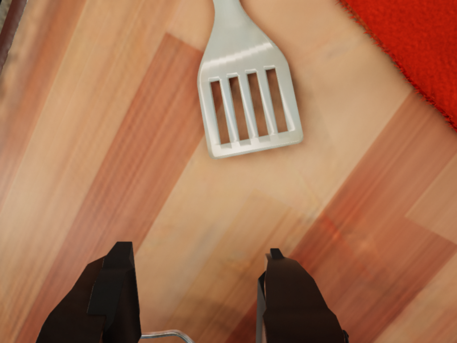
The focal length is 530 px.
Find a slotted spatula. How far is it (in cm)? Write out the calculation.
Position in the image: (230, 45)
Edges: (197, 83), (288, 65)
Span in the image = sqrt((288 - 197)^2 + (83 - 65)^2) = 93 px
True span ≈ 3.3 cm
Depth = focal length * true span / span in the image = 530 * 3.3 / 93 = 18.8 cm
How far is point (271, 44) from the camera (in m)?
0.186
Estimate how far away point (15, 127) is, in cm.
21.0
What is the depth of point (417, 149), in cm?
20.5
